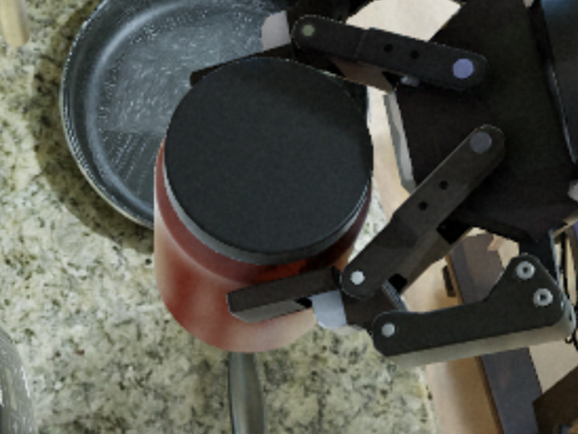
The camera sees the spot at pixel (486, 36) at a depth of 0.457 m.
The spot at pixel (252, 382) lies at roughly 1.157 m from the camera.
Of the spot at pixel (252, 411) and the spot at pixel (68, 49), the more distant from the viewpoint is the spot at pixel (68, 49).
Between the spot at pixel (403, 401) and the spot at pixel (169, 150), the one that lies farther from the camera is the spot at pixel (403, 401).
